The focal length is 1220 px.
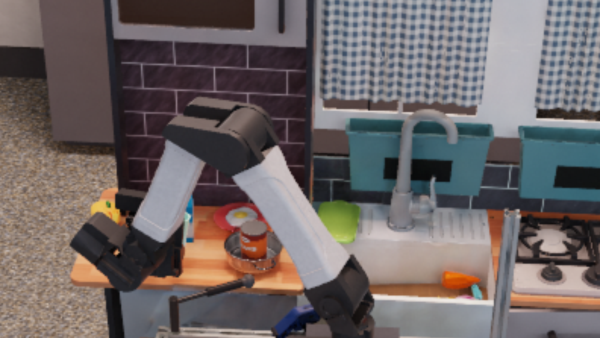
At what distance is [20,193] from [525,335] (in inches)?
66.08

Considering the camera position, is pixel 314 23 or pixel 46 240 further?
pixel 46 240

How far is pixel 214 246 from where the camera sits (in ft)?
6.883

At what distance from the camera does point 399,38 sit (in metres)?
2.047

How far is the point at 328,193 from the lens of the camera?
221.6 centimetres

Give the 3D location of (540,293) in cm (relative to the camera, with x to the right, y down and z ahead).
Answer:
(39.5, 20.4, 198.2)

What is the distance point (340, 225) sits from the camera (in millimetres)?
2142

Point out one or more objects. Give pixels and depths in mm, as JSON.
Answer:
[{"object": "microwave door", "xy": [212, 15], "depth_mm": 1976}, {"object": "tap spout", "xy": [438, 117], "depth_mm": 2032}]

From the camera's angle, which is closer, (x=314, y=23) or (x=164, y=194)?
(x=164, y=194)

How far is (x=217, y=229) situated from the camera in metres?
2.143

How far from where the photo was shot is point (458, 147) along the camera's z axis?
2099mm

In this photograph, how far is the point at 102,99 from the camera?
10.888ft

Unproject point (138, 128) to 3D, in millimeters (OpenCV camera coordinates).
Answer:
(-280, -71, 2136)

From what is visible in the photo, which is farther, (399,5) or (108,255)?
(399,5)

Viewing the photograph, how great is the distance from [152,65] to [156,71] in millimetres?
13

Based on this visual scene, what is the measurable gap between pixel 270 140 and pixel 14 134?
2003mm

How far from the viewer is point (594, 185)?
212.9 cm

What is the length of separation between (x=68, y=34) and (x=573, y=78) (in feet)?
5.246
